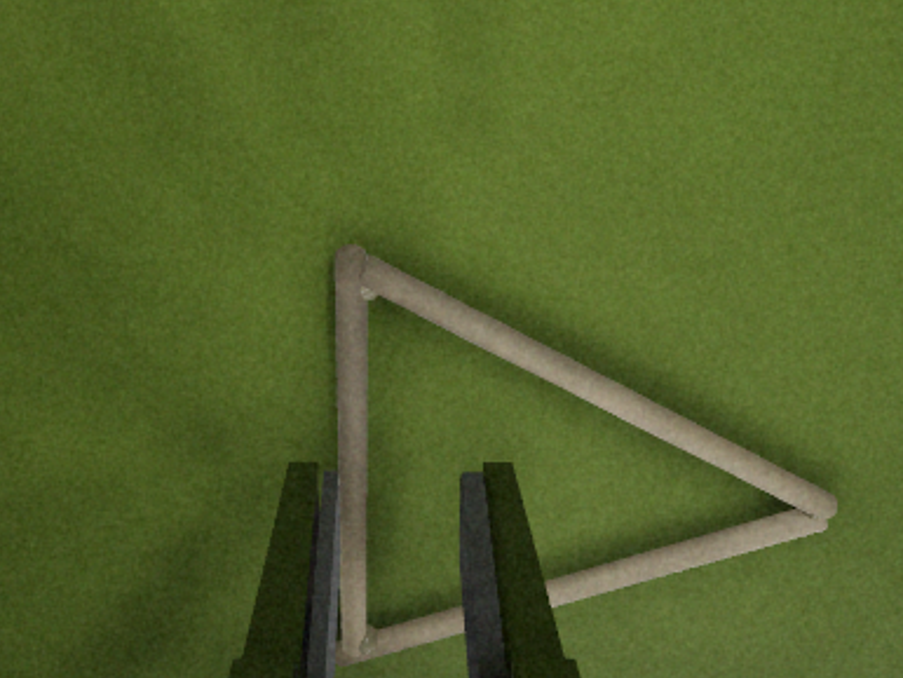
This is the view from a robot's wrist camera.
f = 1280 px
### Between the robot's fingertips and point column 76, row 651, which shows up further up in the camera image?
The robot's fingertips are further up in the camera image.

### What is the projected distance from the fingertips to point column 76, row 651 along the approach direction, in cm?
Close to 5.5 centimetres.

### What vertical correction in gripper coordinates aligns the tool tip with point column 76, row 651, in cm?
The gripper's vertical error to point column 76, row 651, expressed in its own frame, is 7.2 centimetres down.

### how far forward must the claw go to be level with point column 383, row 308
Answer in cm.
2.9 centimetres along the approach axis.

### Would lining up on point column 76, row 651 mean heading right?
no

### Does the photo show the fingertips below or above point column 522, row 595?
The fingertips appear above point column 522, row 595 in the photo.

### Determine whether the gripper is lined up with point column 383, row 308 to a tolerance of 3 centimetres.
yes

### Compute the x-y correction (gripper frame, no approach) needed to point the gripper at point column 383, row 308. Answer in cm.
The gripper should go 0.2 centimetres left and 1.7 centimetres up.

